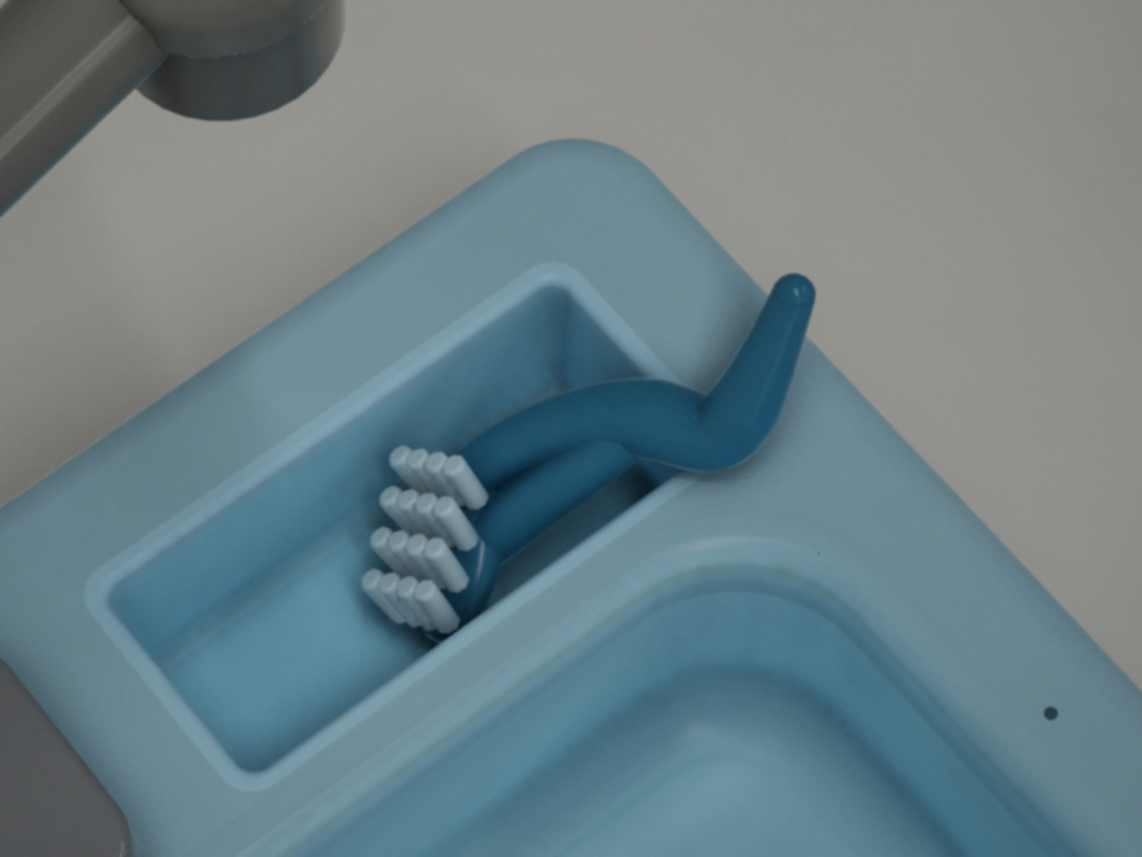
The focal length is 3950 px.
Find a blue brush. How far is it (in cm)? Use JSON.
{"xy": [450, 532], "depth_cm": 62.7}
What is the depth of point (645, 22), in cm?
77.5
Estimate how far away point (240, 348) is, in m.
0.637
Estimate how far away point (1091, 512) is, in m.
0.725
